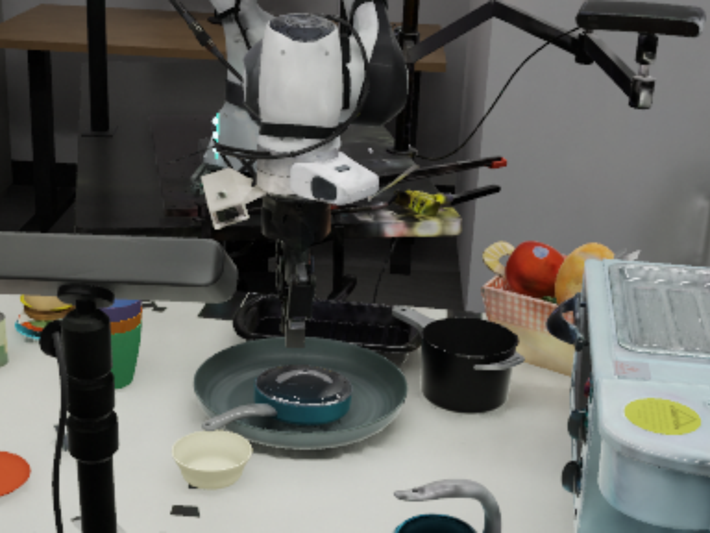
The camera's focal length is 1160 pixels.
measured depth of the grey tray at (644, 302):
1.2 metres
the blue pan at (293, 413) distance to camera:
1.3 metres
depth at the pale yellow bowl at (219, 452):
1.2 metres
the black pot at (452, 382) distance from lens:
1.4 metres
the surface at (32, 350) or the surface at (307, 117) nearer camera:
the surface at (307, 117)
the surface at (191, 124) z-depth:
2.3 metres
Euclidean the black pot at (452, 382)–the blue pan at (293, 413):
0.2 metres
front-most of the surface at (372, 404), the surface at (152, 234):
the surface at (372, 404)
